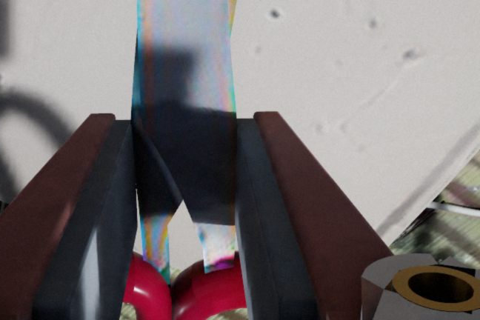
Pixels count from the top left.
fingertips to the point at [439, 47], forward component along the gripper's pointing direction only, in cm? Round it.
12cm more.

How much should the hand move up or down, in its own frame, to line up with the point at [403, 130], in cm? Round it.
The gripper should go 3cm down.

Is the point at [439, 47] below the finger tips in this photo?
No.

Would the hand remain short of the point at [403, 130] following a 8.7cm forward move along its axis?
yes

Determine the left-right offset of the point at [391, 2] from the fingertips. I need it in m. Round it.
Approximately 0.07m right.

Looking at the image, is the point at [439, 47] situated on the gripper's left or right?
Hmm, right.

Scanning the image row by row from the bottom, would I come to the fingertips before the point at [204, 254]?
No.

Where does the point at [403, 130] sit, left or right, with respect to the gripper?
From what I can see, right.

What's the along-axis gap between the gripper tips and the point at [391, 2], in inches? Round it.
Around 5in to go.

